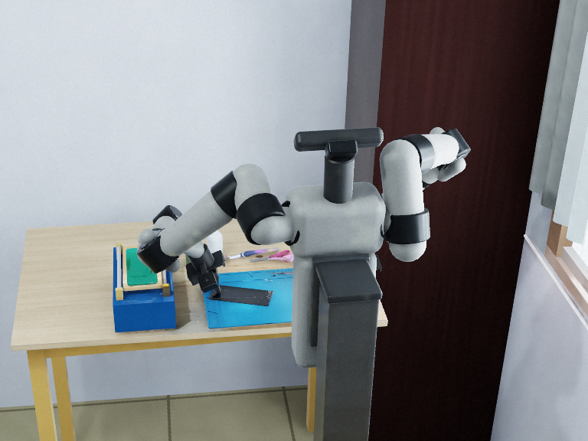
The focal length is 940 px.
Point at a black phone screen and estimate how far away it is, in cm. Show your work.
Location: (230, 292)
Edges: (212, 292), (270, 298)
Size in pixels = √((270 - 212)² + (298 - 292)²) = 58 px
Actual size ≈ 15.7 cm
Depth = focal length · actual size / size in pixels = 940 · 15.7 / 58 = 254.4 cm
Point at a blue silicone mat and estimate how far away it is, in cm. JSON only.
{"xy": [246, 311], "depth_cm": 242.2}
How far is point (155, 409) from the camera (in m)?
3.35
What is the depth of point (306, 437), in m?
3.24
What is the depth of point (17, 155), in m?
2.87
